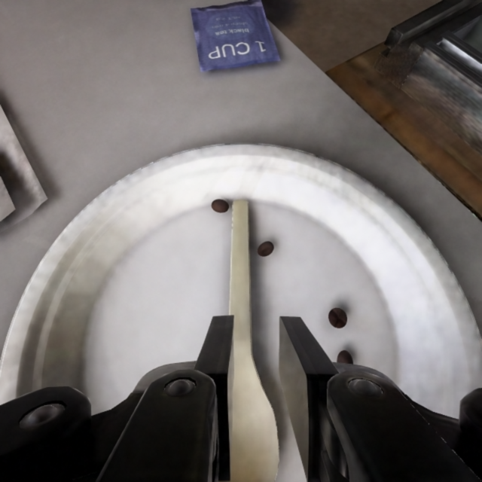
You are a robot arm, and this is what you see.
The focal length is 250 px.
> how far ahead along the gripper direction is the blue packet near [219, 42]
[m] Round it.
0.12 m more.
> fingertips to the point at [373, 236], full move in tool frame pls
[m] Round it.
The fingertips will meet the point at [373, 236] after a gripper-frame move of 0.07 m right, 0.04 m up and 0.06 m forward.
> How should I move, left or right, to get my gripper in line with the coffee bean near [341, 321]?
It's right for the coffee bean near [341, 321].
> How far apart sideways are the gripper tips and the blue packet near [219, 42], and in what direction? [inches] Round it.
1 in left to line up with the blue packet near [219, 42].
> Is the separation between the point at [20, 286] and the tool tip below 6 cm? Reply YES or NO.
NO.
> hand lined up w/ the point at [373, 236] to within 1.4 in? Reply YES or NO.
NO.
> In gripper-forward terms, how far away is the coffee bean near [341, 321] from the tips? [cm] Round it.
About 4 cm, forward only.
